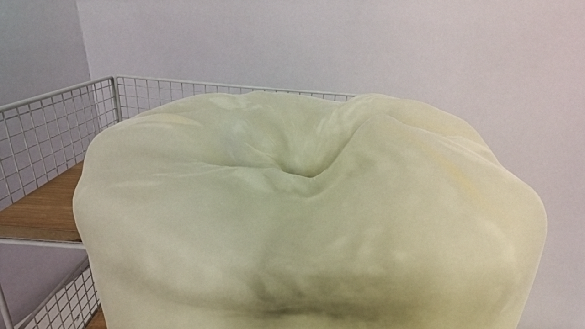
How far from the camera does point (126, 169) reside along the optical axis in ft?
0.251

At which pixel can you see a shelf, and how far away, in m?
(29, 211), 0.239 m

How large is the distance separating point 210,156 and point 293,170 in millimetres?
29

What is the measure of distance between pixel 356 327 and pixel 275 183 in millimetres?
36

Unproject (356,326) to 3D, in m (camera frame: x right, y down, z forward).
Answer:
(0.012, 0.029, 0.062)

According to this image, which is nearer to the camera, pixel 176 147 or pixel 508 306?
pixel 508 306

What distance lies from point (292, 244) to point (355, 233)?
0.038ft

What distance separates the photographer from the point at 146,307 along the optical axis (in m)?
0.066

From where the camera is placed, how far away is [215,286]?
0.058m

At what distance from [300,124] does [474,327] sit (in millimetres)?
77

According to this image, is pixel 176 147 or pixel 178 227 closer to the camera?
pixel 178 227

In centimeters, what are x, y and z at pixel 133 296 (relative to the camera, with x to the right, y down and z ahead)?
(-3.1, 2.5, 6.6)

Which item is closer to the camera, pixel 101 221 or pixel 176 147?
pixel 101 221

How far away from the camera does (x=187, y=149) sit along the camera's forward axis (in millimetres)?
91

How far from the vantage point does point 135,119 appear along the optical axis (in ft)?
0.327

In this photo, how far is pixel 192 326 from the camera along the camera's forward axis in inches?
2.50

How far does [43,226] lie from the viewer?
22.4 centimetres

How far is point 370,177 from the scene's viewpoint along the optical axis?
73 mm
